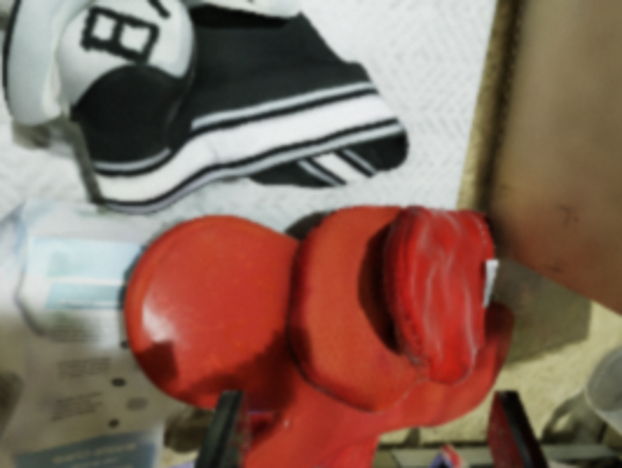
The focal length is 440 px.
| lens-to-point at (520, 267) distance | 17 inches |
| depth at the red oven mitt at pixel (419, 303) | 10 inches |
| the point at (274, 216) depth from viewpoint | 13 inches |
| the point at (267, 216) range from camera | 13 inches |
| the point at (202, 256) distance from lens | 10 inches |
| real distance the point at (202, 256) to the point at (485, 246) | 9 inches |
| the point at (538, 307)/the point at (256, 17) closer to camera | the point at (256, 17) |
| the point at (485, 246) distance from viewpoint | 14 inches |
